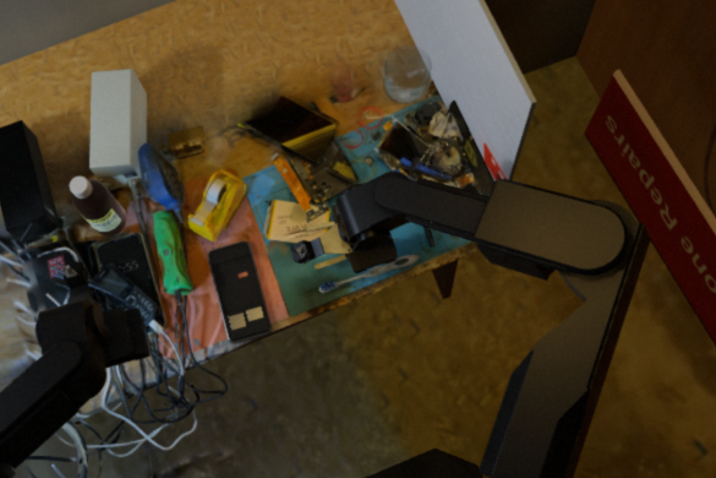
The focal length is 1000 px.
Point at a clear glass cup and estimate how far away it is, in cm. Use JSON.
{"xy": [403, 65], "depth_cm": 152.5}
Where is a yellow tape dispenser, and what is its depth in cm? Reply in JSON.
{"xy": [218, 194], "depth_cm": 153.2}
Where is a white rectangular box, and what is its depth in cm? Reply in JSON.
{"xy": [129, 107], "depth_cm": 153.9}
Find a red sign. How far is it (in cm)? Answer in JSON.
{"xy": [654, 170], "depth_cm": 210.0}
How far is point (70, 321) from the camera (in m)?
1.18
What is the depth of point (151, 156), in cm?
155.6
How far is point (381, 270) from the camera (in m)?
1.51
